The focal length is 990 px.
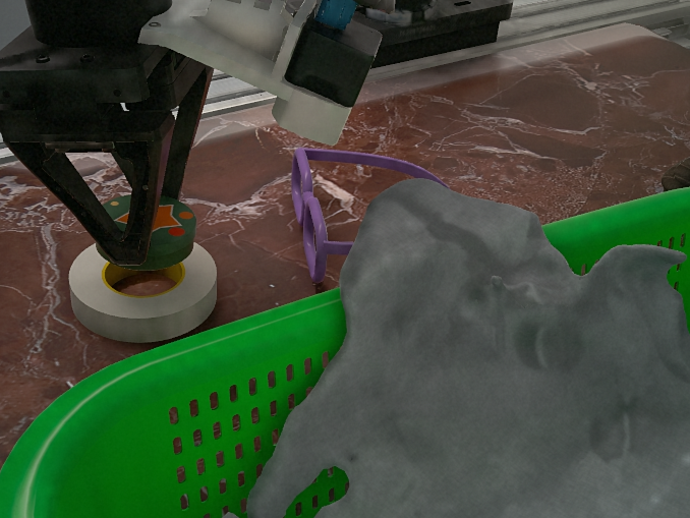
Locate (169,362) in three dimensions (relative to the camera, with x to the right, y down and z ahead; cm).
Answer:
(-5.6, 3.3, 31.8)

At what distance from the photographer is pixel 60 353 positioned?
46.4 centimetres

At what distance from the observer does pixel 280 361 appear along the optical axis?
1.109 feet

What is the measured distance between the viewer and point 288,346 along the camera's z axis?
1.108 ft

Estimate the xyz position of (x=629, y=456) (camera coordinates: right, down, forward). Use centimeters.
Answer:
(10.6, 7.4, 36.7)

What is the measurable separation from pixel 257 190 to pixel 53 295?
146mm

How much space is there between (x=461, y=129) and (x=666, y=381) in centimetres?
32.5

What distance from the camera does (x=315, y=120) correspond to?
1.334 feet

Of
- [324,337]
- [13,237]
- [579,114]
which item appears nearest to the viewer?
[324,337]

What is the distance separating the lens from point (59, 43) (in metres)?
0.396

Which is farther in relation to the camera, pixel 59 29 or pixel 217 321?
pixel 217 321

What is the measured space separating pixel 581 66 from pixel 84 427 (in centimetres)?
58.6

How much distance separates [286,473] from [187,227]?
0.165 meters

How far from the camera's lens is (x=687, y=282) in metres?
0.445

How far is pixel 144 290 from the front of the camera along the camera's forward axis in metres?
0.507

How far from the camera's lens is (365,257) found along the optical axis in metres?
0.347

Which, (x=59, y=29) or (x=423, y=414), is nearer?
(x=423, y=414)

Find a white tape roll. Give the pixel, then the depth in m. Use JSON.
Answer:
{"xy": [163, 309], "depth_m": 0.472}

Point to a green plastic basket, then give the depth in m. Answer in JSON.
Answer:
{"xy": [75, 469], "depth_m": 0.293}
